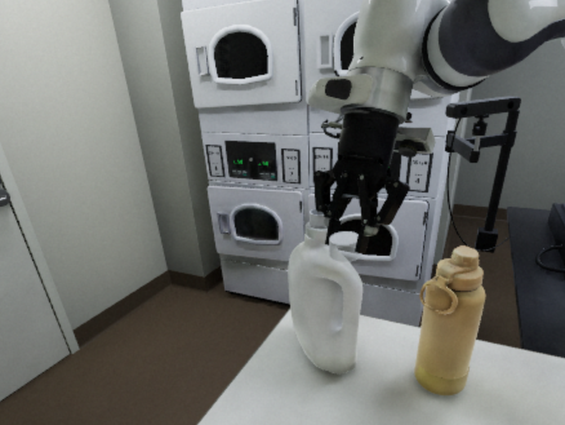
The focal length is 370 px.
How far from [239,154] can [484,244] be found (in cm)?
141.6

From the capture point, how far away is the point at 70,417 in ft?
5.644

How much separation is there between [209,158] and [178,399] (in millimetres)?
1382

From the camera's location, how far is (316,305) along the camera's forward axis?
0.643 meters

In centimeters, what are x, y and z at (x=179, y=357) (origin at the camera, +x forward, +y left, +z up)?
(208.7, 59.0, -86.0)

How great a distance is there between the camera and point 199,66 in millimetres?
2141

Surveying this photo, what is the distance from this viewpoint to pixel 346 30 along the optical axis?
5.786 ft

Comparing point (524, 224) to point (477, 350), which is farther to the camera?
point (524, 224)

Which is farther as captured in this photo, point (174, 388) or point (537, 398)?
point (174, 388)

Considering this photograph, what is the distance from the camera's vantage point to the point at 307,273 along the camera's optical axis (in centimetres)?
63.2

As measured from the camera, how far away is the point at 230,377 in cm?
189.8

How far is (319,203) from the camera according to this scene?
0.535 metres

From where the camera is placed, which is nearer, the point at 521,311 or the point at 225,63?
the point at 521,311

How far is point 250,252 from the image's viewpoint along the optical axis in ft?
7.909

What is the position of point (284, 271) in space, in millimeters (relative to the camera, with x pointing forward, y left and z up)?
(2367, -24, -408)

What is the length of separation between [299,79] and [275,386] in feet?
5.280

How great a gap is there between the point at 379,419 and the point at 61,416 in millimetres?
1822
